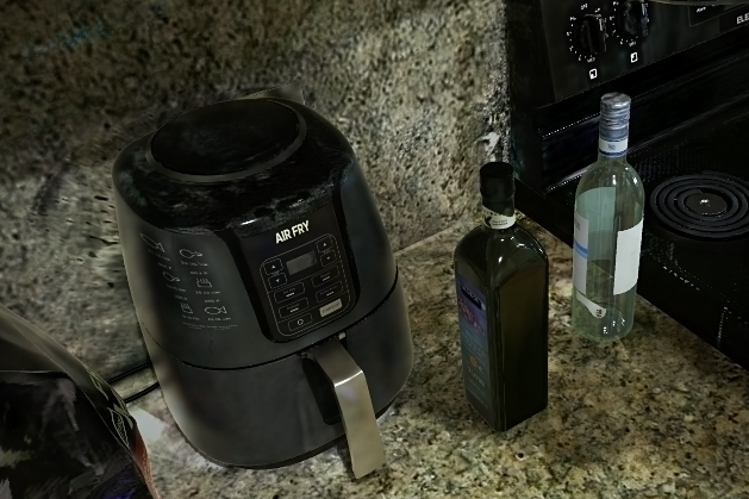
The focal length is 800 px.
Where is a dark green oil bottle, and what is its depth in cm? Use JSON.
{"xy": [497, 370], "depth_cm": 80.7}
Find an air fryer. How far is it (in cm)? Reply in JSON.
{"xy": [279, 400], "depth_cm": 76.7}
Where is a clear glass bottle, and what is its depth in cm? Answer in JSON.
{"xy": [616, 257], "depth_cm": 88.2}
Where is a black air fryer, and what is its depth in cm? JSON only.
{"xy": [243, 272], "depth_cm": 69.1}
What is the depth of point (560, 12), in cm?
99.5
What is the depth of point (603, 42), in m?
1.009
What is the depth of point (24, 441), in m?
0.656
